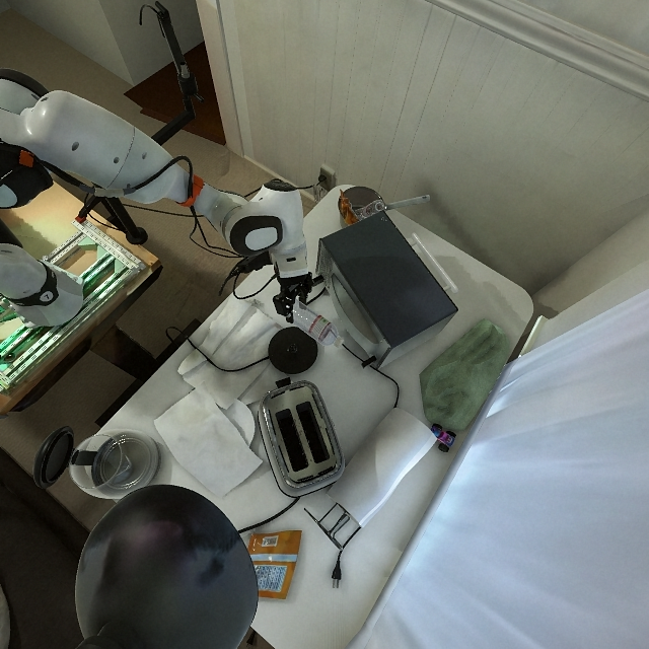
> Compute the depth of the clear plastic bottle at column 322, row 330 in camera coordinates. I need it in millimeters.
930 mm.
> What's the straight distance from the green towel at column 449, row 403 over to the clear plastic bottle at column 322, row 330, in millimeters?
425 mm.
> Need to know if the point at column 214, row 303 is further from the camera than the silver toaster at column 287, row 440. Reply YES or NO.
YES.
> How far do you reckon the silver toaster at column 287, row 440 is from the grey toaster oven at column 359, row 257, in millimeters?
506 mm.
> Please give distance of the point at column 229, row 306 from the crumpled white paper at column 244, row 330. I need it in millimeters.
81 mm.
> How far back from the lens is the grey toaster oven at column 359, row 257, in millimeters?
970 mm.
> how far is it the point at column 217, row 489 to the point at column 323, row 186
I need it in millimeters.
1652 mm.
